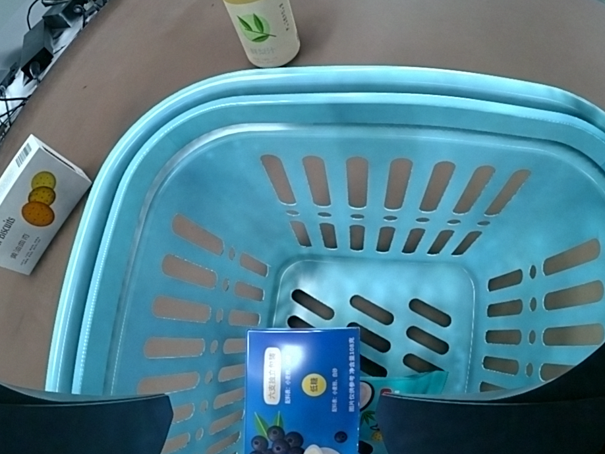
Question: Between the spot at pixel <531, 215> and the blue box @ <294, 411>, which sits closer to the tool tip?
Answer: the blue box @ <294, 411>

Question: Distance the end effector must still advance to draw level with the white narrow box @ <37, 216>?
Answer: 22.5 cm

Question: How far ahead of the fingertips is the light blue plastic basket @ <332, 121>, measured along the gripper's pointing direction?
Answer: 4.5 cm

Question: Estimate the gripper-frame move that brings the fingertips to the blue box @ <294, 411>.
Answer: right 1.1 cm, down 4.8 cm, forward 4.0 cm

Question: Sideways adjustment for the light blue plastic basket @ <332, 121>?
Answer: right 2.2 cm

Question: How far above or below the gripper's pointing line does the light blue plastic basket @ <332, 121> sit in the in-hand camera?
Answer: up 9.5 cm

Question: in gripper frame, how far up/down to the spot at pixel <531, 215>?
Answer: up 5.3 cm

